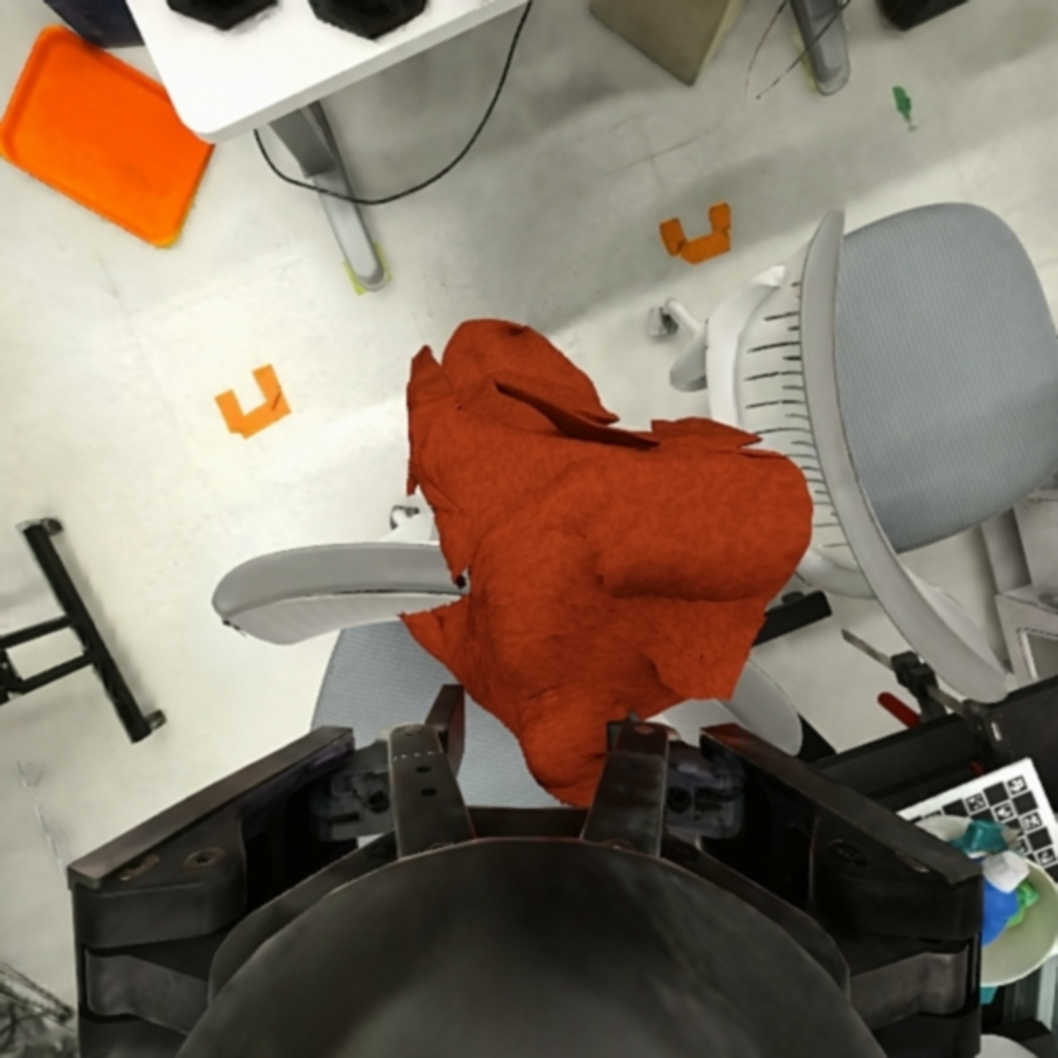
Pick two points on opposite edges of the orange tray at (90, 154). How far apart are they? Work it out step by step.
True size ≈ 44.1 cm
Edge pixels: (16, 83), (198, 189)
Size in pixels = √((198 − 16)² + (189 − 83)²) = 211 px
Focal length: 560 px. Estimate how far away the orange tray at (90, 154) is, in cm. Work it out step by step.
Depth = focal length × true size / size in pixels = 560 × 44.1 / 211 = 117.0 cm
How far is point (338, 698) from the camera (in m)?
0.810
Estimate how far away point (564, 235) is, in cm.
125.6
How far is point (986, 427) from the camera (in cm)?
83.0
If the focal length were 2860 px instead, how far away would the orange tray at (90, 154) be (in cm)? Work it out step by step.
Depth = focal length × true size / size in pixels = 2860 × 44.1 / 211 = 597.8 cm
